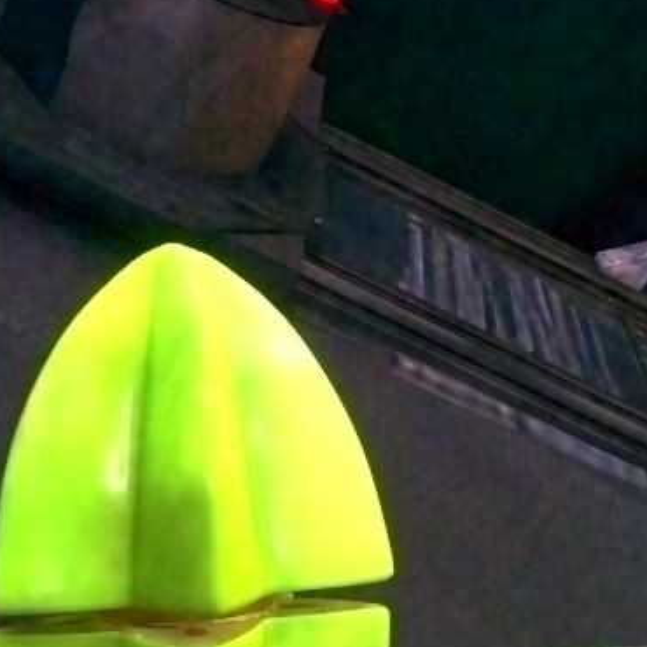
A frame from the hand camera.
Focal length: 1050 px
* **closest to lens, the point at column 347, row 387 or the point at column 558, row 93:** The point at column 347, row 387.
* **estimated 3D distance, the point at column 626, row 0 to the point at column 347, row 387:** 316 mm.
* **camera depth of the point at column 602, row 572:** 406 mm.
* **camera range to the point at column 459, row 497:** 399 mm.
